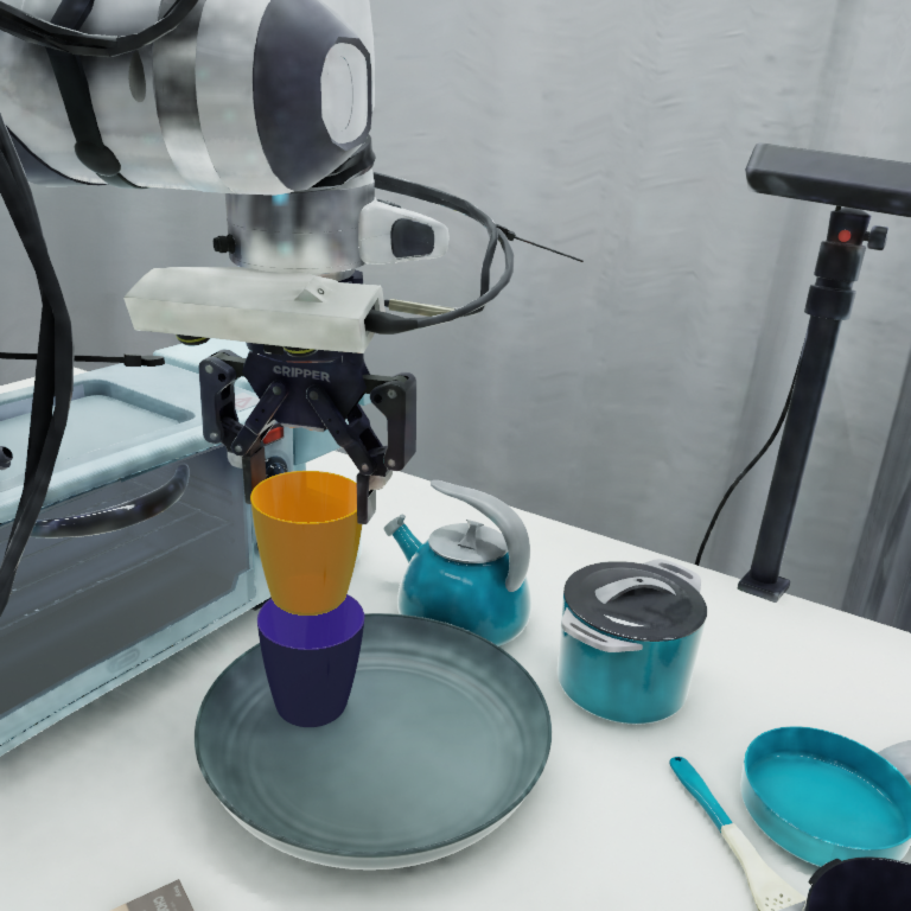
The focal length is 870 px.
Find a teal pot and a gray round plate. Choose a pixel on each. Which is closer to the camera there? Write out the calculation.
Teal pot: pixel (601, 679), depth ≈ 66.5 cm
Gray round plate: pixel (348, 792), depth ≈ 59.1 cm
Comparison: 59.1 < 66.5
Closer: gray round plate
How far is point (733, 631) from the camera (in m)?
0.804
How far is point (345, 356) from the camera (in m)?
0.534
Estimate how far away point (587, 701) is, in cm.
68.1
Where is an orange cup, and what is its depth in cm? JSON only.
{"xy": [294, 530], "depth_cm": 56.4}
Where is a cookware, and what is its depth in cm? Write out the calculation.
Location: (653, 601)
Edge pixels: (564, 587), (706, 615)
Apparent span = √((706 - 564)² + (615 - 587)²) = 145 px
Actual span ≈ 11.1 cm
Distance from the camera = focal length × actual span / apparent span = 870 × 11.1 / 145 = 66.6 cm
